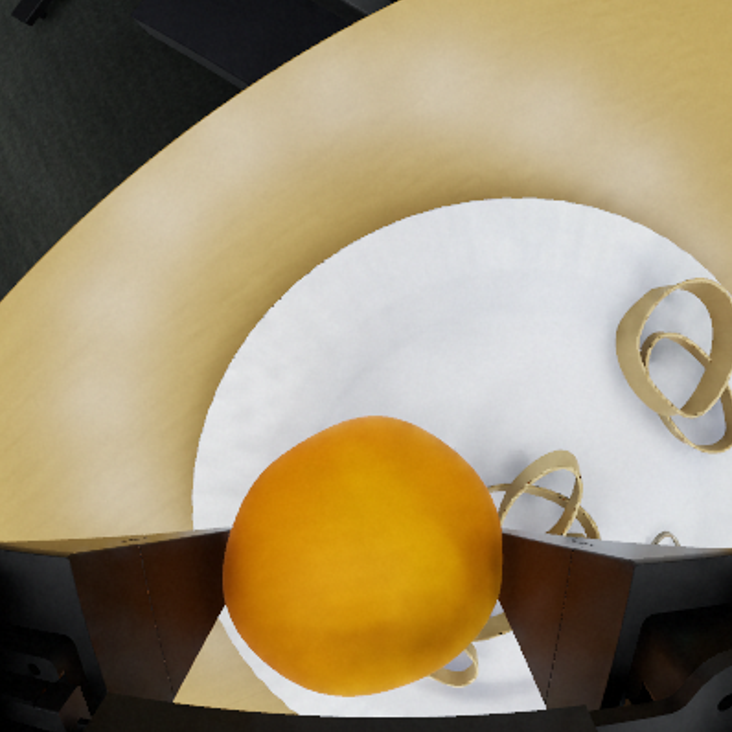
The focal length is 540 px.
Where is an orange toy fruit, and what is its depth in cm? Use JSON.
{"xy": [337, 550], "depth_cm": 10.4}
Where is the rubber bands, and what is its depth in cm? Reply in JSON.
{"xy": [712, 372], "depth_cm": 15.3}
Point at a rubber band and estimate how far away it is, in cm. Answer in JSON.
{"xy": [543, 464], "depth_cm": 16.1}
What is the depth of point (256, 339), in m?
0.158
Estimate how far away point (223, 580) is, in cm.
12.2
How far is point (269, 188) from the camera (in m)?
0.166
